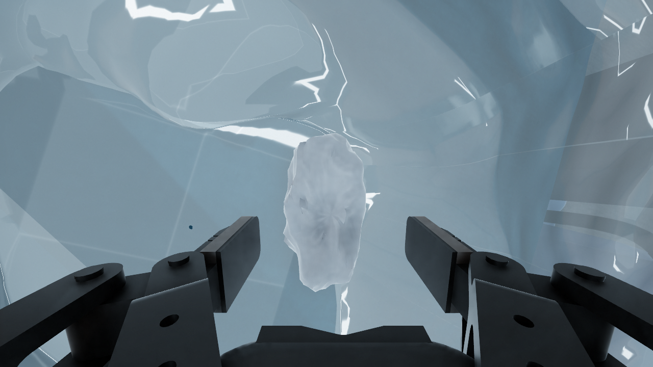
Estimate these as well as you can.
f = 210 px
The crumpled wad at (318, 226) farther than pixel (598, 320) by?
Around 6.7 cm.
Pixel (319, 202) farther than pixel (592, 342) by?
Around 6.4 cm.
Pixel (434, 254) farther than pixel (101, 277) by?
Around 2.5 cm.
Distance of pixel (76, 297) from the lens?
Around 4.6 cm.
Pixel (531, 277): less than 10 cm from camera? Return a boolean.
True
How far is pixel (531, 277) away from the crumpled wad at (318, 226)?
Around 8.4 cm.
